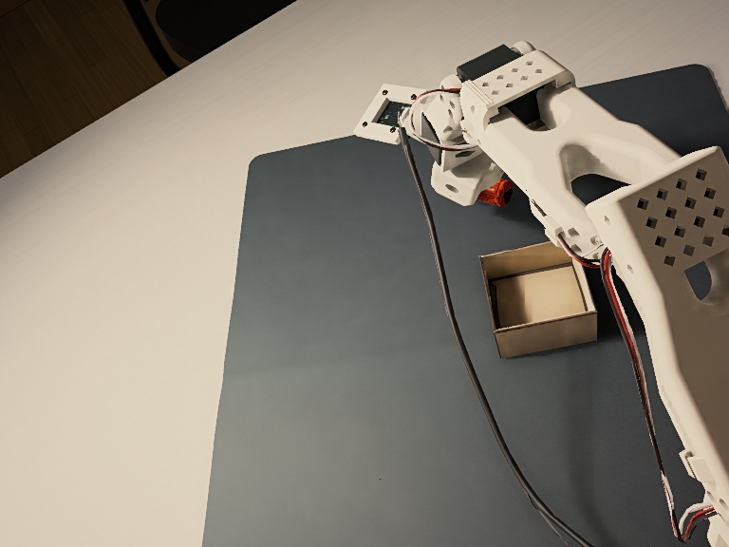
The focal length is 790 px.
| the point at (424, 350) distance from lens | 0.546 metres |
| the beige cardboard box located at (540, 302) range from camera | 0.536 metres |
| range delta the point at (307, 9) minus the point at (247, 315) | 0.241 metres |
